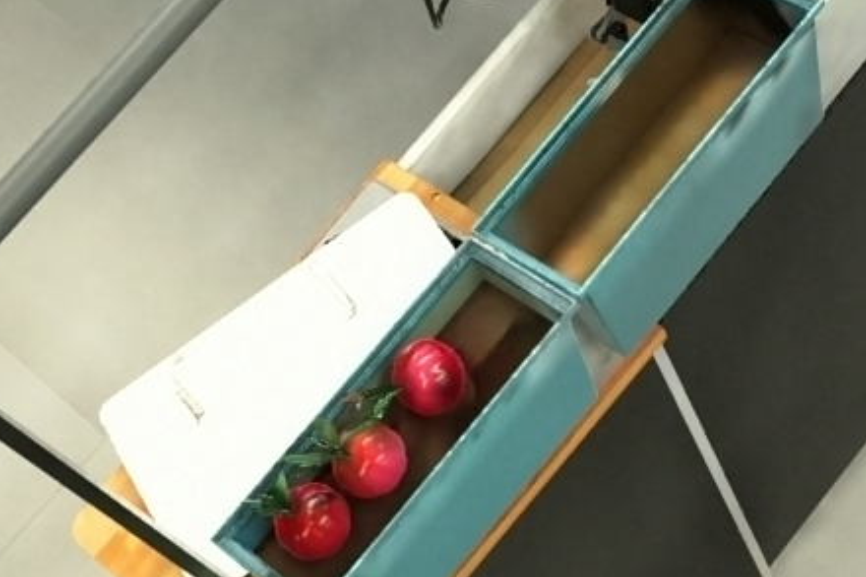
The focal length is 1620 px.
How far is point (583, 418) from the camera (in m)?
1.18
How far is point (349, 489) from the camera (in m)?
1.03
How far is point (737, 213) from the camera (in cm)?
114.2
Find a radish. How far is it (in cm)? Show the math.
Position in the image: (317, 532)
Edges: (277, 536), (329, 486)
Apparent span = sqrt((329 - 277)^2 + (536 - 486)^2) = 72 px
Physical span: about 4.5 cm
Distance from the camera = focal length * physical span / apparent span = 1620 * 4.5 / 72 = 101.2 cm
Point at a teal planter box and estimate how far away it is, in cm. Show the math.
Position in the image: (699, 115)
Edges: (600, 76), (753, 204)
Apparent span = sqrt((753 - 600)^2 + (204 - 76)^2) = 199 px
Physical span: about 14.3 cm
Distance from the camera = focal length * physical span / apparent span = 1620 * 14.3 / 199 = 116.4 cm
